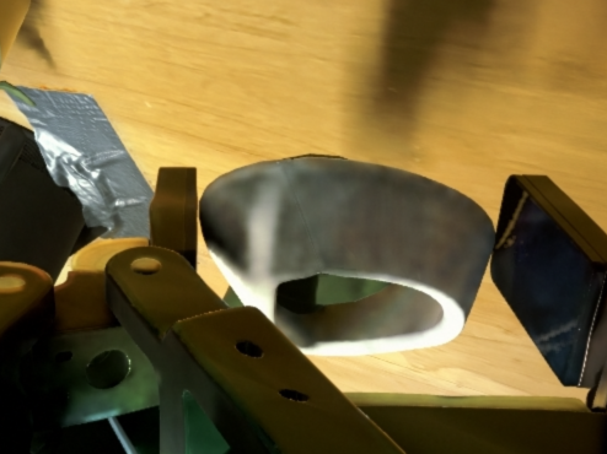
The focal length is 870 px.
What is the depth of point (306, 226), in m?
0.123
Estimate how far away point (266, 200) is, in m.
0.125
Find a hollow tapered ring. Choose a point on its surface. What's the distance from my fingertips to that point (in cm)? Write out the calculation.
Where the fingertips would meet: at (340, 208), depth ≈ 16.9 cm
Hollow tapered ring: at (392, 265), depth ≈ 12.6 cm
Ahead = object depth - fingertip depth = 12.6 - 16.9 = -4.3 cm
Right of the fingertips ≈ -0.1 cm
Down from the fingertips ≈ 1.0 cm
Total distance = sqrt(ahead^2 + right^2 + down^2) = sqrt((-4.3)^2 + (-0.1)^2 + 1.0^2) = 4.4 cm
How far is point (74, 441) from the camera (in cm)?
91.2
